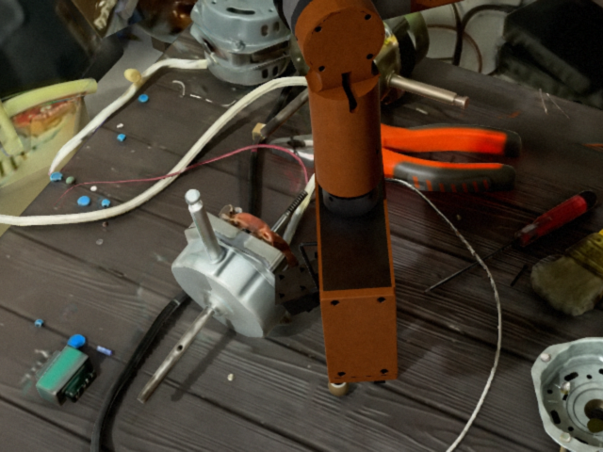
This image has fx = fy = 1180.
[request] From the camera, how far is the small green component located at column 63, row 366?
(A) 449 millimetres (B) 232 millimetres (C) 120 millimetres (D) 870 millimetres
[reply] D
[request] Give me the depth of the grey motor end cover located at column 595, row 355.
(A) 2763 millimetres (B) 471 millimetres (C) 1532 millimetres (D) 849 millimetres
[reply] D
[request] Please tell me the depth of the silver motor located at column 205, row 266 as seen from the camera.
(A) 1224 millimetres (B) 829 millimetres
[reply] B
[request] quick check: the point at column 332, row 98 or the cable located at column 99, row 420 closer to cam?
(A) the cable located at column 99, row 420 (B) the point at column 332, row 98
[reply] B
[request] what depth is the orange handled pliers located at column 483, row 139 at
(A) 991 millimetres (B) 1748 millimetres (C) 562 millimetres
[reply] A
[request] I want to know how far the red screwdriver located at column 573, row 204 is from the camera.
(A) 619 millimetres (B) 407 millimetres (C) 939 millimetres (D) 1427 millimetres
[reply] C
